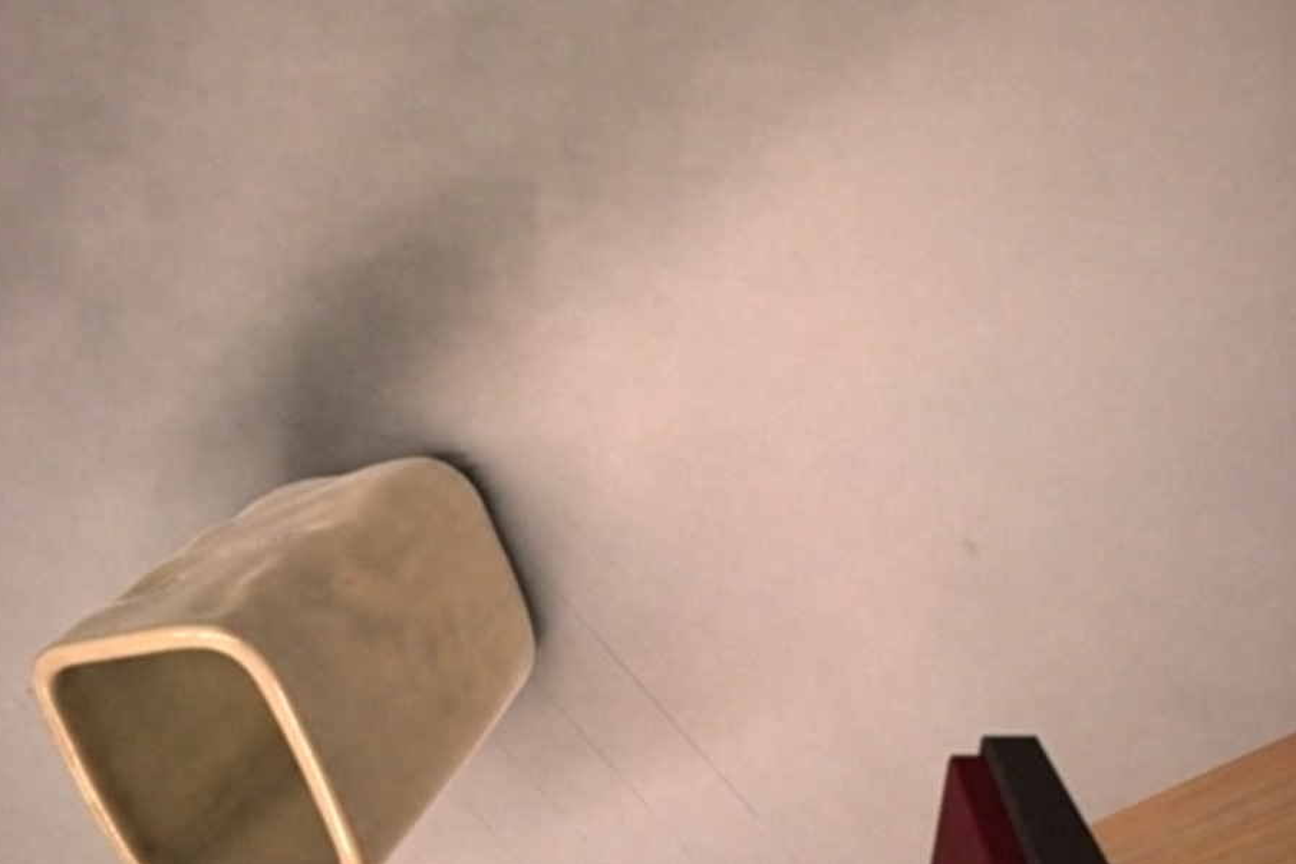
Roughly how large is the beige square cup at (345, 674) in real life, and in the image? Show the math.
Real span ≈ 12.6 cm
Edges: (101, 830), (510, 569)
Span in the image = √((510 − 101)² + (830 − 569)²) = 485 px
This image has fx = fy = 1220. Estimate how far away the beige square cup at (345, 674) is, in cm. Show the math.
Depth = focal length × real span / span in the image = 1220 × 12.6 / 485 = 31.7 cm
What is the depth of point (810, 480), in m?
0.32
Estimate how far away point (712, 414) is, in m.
0.33
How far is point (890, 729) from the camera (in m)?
0.34
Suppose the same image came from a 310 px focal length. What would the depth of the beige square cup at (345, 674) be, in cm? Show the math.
Depth = focal length × real span / span in the image = 310 × 12.6 / 485 = 8.1 cm
